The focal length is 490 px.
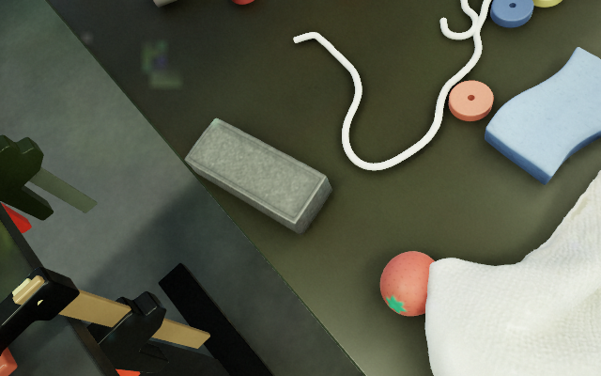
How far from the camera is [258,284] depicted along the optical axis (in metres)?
1.179

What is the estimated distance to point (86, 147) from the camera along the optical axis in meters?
1.465

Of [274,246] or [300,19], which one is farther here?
[300,19]

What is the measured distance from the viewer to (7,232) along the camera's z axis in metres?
0.366

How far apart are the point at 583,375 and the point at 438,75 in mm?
274

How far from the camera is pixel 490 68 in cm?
44.9

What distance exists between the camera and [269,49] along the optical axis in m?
0.513

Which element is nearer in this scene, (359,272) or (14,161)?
(359,272)

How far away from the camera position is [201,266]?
1.230 meters

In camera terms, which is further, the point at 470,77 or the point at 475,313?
the point at 470,77

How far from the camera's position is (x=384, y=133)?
0.445 m

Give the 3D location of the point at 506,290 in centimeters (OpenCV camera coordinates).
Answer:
(13.3, 6.6, 31.7)

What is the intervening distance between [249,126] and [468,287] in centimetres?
25.5

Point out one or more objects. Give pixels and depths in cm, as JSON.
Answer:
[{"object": "blue sponge", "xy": [554, 116], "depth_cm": 39.4}, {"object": "grey block", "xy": [235, 166], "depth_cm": 43.0}, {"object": "white cord", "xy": [461, 74], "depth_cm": 44.0}, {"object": "orange disc", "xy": [464, 104], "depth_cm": 42.7}]

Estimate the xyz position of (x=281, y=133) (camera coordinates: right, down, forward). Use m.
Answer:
(-0.018, -0.052, 0.468)

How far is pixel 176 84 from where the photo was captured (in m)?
0.522

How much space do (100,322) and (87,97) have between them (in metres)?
1.362

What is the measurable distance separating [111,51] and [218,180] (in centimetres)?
24.8
